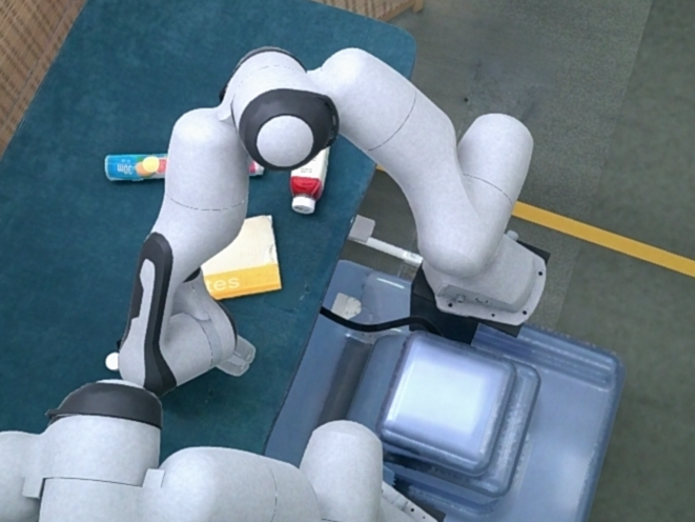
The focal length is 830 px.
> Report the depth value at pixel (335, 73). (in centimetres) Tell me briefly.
Maybe 103 centimetres.
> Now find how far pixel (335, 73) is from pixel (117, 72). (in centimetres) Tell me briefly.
Approximately 82 centimetres.
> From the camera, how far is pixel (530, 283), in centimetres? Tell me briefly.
Depth: 144 centimetres.
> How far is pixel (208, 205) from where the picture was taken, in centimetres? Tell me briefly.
107 centimetres or so.
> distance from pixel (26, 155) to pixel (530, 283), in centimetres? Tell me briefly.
Straight line: 101 centimetres.
